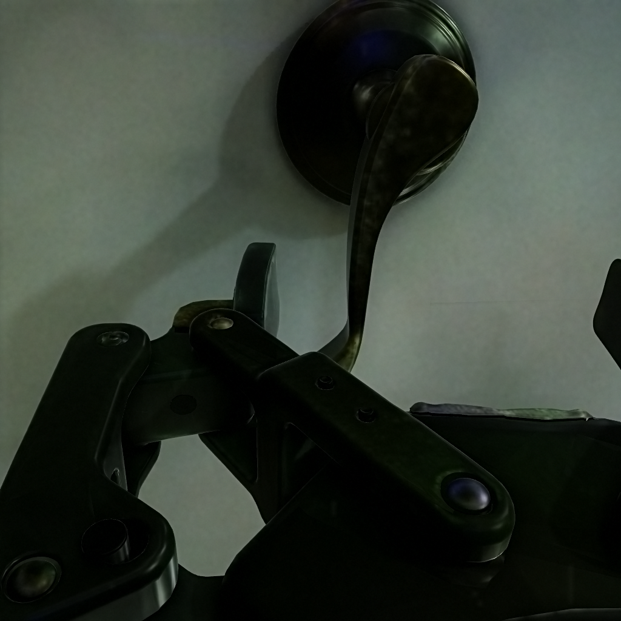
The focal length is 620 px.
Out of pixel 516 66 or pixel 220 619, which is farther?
pixel 516 66

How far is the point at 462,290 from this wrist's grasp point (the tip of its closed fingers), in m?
0.073

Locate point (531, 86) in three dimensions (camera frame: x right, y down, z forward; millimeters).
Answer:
(75, -76, 209)

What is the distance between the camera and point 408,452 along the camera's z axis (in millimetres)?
81

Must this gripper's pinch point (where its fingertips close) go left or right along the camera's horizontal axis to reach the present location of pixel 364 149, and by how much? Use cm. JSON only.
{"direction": "left", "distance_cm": 2.0}

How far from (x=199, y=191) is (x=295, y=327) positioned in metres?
0.063

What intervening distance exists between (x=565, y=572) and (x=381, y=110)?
113mm

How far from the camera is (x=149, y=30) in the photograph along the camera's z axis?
0.191 meters

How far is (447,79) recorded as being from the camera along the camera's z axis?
14.8 cm

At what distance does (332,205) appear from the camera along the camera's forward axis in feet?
0.721

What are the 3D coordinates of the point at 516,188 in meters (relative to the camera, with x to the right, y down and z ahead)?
(0.075, -0.044, 0.224)

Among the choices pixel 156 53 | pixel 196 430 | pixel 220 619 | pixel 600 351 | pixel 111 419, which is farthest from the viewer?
pixel 600 351

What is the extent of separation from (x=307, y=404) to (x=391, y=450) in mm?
15

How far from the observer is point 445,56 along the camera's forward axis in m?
0.190

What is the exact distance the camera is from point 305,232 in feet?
0.732

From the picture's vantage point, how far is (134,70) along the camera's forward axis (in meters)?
0.195

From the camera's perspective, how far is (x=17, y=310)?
0.225 meters

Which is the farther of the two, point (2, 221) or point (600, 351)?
point (600, 351)

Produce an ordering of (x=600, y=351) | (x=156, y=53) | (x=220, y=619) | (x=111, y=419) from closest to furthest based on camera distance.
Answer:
(x=220, y=619), (x=111, y=419), (x=156, y=53), (x=600, y=351)

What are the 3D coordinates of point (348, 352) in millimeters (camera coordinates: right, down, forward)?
(11, 12, 180)

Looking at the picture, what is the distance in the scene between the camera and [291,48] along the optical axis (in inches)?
7.74

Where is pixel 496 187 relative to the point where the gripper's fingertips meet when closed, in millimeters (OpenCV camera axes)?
(33, -31, 52)

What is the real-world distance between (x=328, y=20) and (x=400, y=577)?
0.539ft

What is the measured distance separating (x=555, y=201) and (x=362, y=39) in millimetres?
95

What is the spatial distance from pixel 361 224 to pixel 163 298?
97mm

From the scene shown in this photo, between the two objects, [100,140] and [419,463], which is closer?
[419,463]

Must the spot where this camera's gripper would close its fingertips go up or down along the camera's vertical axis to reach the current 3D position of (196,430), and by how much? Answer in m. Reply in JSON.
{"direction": "down", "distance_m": 0.037}
